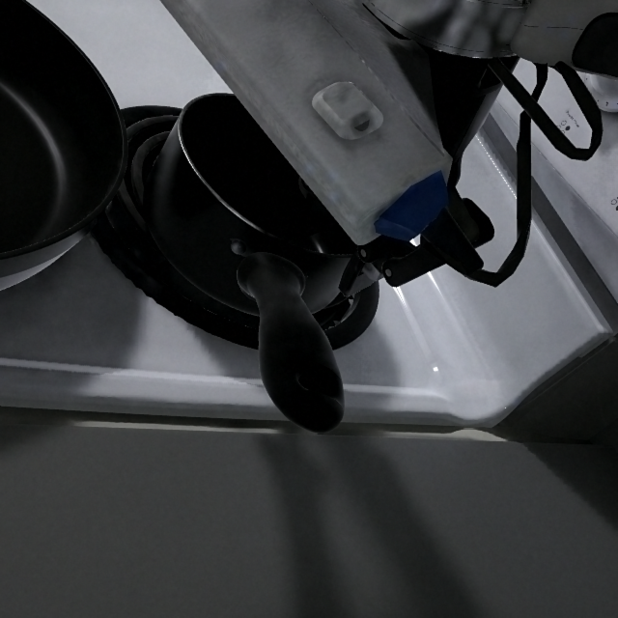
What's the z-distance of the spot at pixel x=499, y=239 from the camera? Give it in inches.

That's 22.8 in.

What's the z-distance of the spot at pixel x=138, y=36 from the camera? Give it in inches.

That's 25.8 in.

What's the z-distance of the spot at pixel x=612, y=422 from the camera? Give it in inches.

That's 24.3 in.

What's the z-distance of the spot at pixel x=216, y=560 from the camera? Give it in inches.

That's 14.3 in.

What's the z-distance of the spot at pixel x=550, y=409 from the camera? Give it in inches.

That's 21.9 in.

